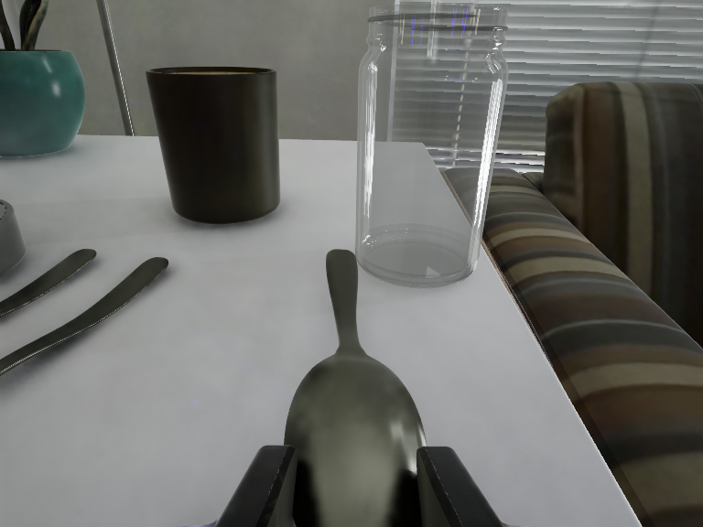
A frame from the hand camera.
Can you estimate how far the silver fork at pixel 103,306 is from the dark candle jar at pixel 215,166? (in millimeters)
123 millimeters

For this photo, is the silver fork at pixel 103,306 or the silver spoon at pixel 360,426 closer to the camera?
the silver spoon

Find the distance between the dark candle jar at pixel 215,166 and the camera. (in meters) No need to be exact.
0.31 meters

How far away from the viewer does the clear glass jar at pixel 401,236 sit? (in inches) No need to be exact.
9 inches

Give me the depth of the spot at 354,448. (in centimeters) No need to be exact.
9 centimeters

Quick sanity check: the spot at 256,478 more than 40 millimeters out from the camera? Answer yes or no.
yes

